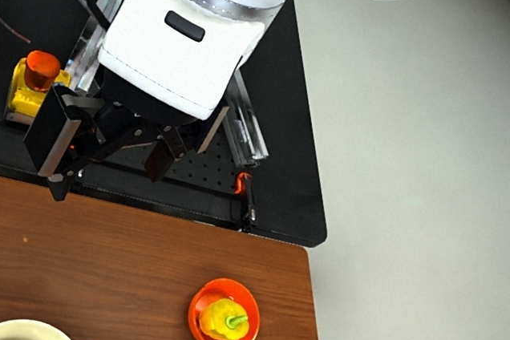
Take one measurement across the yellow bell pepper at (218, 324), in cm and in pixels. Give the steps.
Real size ≈ 5.3 cm
Edges: (203, 332), (245, 311)
Apparent size = √((245 - 203)² + (332 - 311)²) = 47 px
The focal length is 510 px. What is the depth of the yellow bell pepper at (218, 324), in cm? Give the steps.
Depth = focal length × real size / apparent size = 510 × 5.3 / 47 = 57.5 cm
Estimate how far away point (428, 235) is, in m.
1.914
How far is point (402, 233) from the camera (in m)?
1.846
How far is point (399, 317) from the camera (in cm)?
163.7
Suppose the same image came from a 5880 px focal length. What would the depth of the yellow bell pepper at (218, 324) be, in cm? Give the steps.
Depth = focal length × real size / apparent size = 5880 × 5.3 / 47 = 663.1 cm
